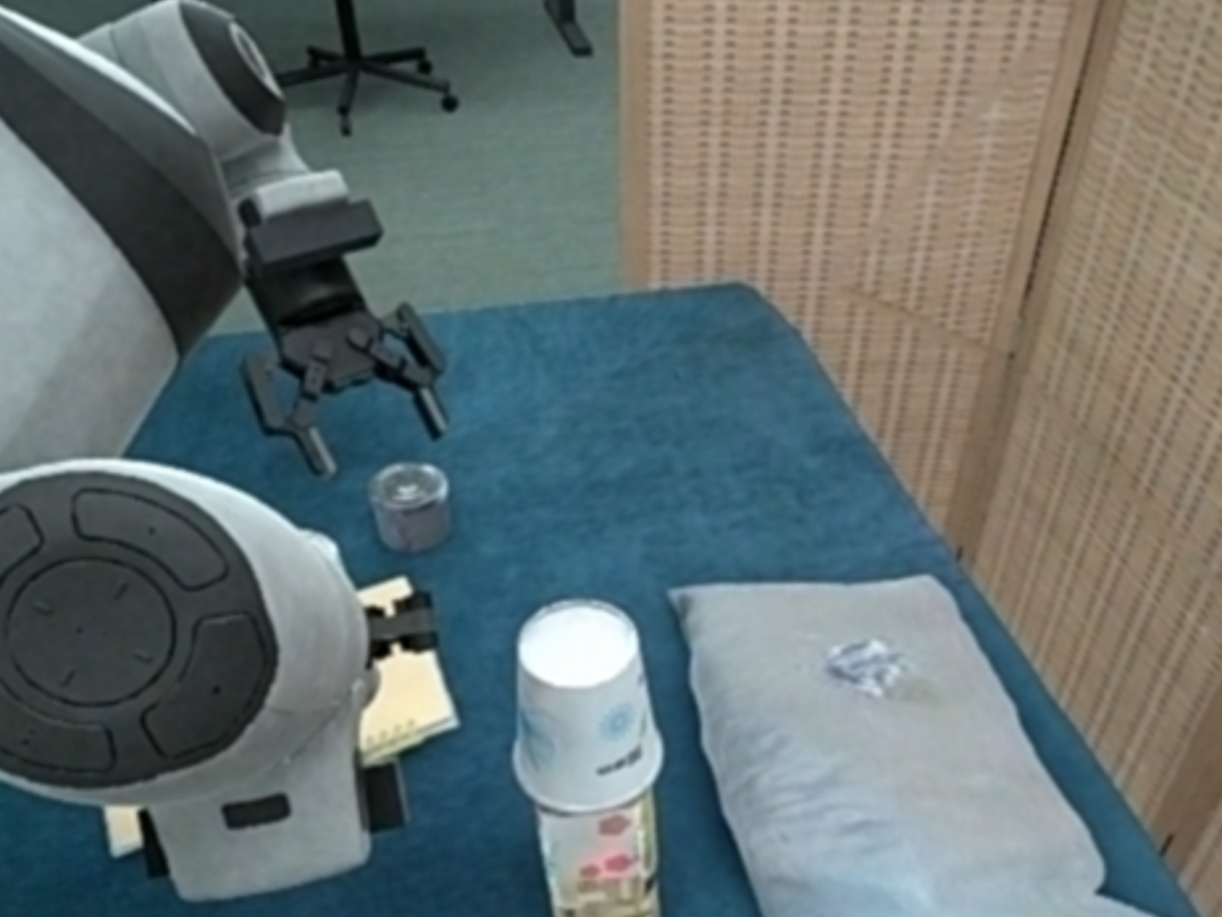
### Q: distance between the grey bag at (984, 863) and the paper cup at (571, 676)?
About 28.2 cm.

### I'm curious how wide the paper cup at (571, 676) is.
About 5.9 cm.

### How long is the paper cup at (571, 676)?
About 10.0 cm.

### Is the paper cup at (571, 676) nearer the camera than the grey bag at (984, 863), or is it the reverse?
The paper cup.

